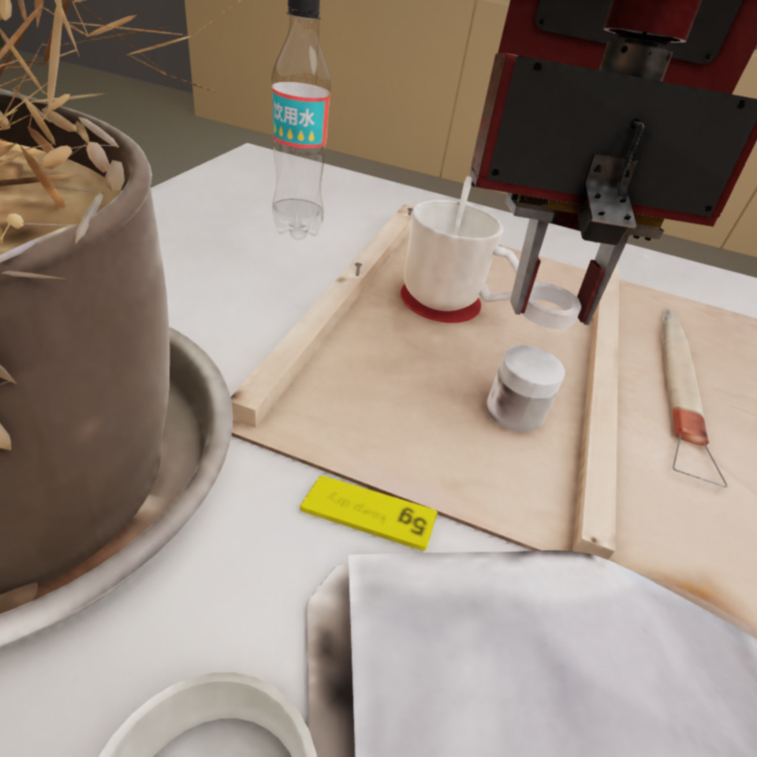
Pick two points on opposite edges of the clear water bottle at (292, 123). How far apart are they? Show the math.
Actual span ≈ 5.8 cm
Edge pixels: (272, 123), (327, 123)
Apparent span = 327 - 272 = 55 px
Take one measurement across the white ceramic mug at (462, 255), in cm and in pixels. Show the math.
Actual span ≈ 11.2 cm
Edge pixels: (455, 309), (469, 205)
Apparent span = √((469 - 455)² + (309 - 205)²) = 105 px
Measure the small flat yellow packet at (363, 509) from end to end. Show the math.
Actual span ≈ 8.5 cm
Edge pixels: (308, 493), (432, 531)
Apparent span = √((432 - 308)² + (531 - 493)²) = 130 px
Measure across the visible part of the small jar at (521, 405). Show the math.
Actual span ≈ 4.8 cm
Edge pixels: (489, 393), (546, 416)
Apparent span = √((546 - 489)² + (416 - 393)²) = 61 px
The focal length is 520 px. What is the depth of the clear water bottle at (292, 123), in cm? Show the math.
Distance from the camera = focal length · actual span / apparent span = 520 · 5.8 / 55 = 54.8 cm
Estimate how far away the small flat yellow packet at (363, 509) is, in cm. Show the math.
Distance from the camera = focal length · actual span / apparent span = 520 · 8.5 / 130 = 34.0 cm
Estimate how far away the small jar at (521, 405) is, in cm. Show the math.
Distance from the camera = focal length · actual span / apparent span = 520 · 4.8 / 61 = 40.9 cm
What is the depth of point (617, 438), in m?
0.435
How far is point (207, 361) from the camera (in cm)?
37.8
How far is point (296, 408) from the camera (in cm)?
40.6
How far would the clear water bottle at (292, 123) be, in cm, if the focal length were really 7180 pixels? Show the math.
Distance from the camera = focal length · actual span / apparent span = 7180 · 5.8 / 55 = 757.2 cm
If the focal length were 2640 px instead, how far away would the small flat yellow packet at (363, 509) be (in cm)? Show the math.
Distance from the camera = focal length · actual span / apparent span = 2640 · 8.5 / 130 = 172.6 cm
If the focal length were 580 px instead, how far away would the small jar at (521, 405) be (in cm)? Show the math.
Distance from the camera = focal length · actual span / apparent span = 580 · 4.8 / 61 = 45.6 cm
